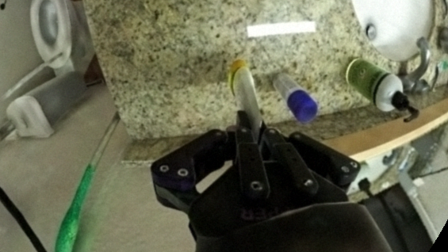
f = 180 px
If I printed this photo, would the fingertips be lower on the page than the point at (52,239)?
No.
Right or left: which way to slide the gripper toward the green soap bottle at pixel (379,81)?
Right.
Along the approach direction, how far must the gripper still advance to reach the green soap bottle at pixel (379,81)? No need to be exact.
Approx. 0.06 metres.
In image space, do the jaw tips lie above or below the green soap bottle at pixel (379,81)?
Below.
